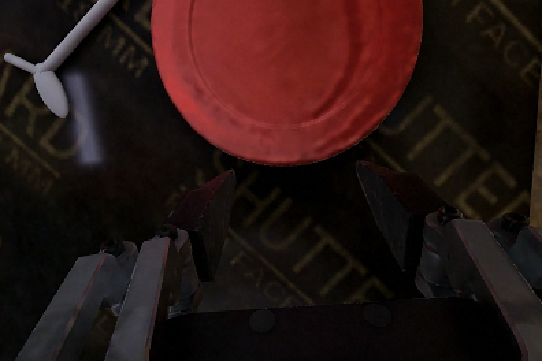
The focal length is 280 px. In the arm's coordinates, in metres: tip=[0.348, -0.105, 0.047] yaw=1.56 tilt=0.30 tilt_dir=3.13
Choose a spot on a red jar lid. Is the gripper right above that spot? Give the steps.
Red jar lid: at (286, 14)
Where the gripper would land: (293, 164)
Gap right in the picture ≈ 0.001 m
Gap up in the picture ≈ 0.072 m
Picture right, in the arm's axes = (cos(yaw), sin(yaw)) = (cos(1.56), sin(1.56)) = (0.011, 1.000)
Picture up, in the arm's axes = (-sin(yaw), cos(yaw)) = (-1.000, 0.011)
Move = gap right × picture right + gap up × picture up = 0.001 × (0.011, 1.000) + 0.072 × (-1.000, 0.011) = (-0.072, 0.002) m
Goal = tip + move = (0.348, -0.105) + (-0.072, 0.002) = (0.276, -0.103) m
Length of the move = √((-0.072)² + 0.002²) = 0.072 m
Lined up (within 0.02 m)? 0.072 ≥ 0.02, so no
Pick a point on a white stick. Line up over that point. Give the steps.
White stick: at (48, 86)
Where the gripper would land: (293, 164)
Gap right in the picture ≈ -0.132 m
Gap up in the picture ≈ 0.054 m
Picture right, in the arm's axes = (cos(yaw), sin(yaw)) = (cos(1.56), sin(1.56)) = (0.011, 1.000)
Picture up, in the arm's axes = (-sin(yaw), cos(yaw)) = (-1.000, 0.011)
Move = gap right × picture right + gap up × picture up = -0.132 × (0.011, 1.000) + 0.054 × (-1.000, 0.011) = (-0.055, -0.131) m
Goal = tip + move = (0.348, -0.105) + (-0.055, -0.131) = (0.293, -0.236) m
Length of the move = √((-0.055)² + (-0.131)²) = 0.142 m
Lined up before the move (within 0.02 m)? 0.142 ≥ 0.02, so no
